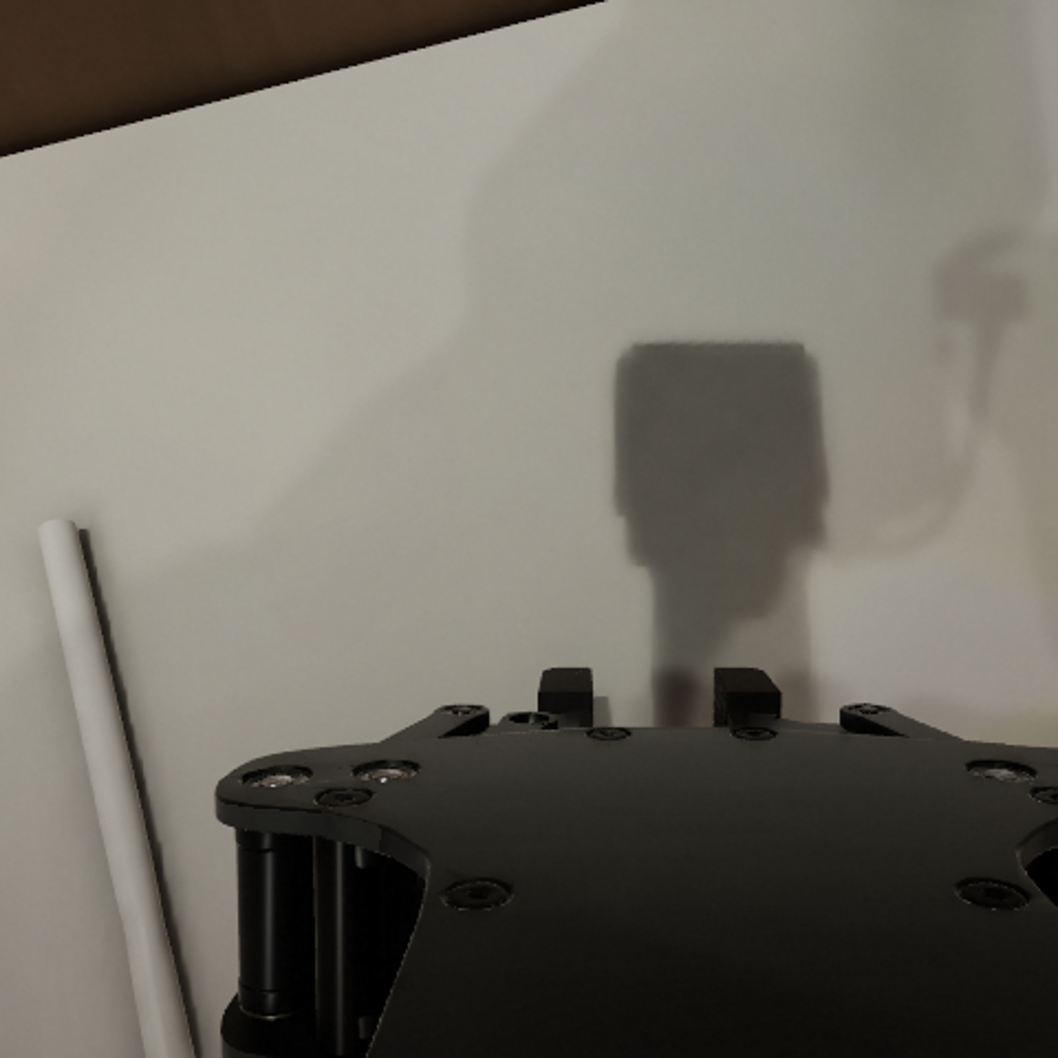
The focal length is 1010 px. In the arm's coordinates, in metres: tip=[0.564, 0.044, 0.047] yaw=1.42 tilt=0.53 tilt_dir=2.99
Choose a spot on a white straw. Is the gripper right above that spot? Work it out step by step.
White straw: pixel (173, 1026)
Where the gripper would land: (641, 778)
Gap right in the image ≈ -0.082 m
Gap up in the image ≈ -0.045 m
Image right, in the arm's axes = (cos(yaw), sin(yaw)) = (cos(1.42), sin(1.42)) = (0.150, 0.989)
Image up, in the arm's axes = (-sin(yaw), cos(yaw)) = (-0.989, 0.150)
Move = gap right × image right + gap up × image up = -0.082 × (0.150, 0.989) + (-0.045) × (-0.989, 0.150) = (0.032, -0.088) m
Target = tip + move = (0.564, 0.044) + (0.032, -0.088) = (0.596, -0.044) m
Length of the move = √(0.032² + (-0.088)²) = 0.094 m
Lined up (within 0.02 m)? 0.094 ≥ 0.02, so no
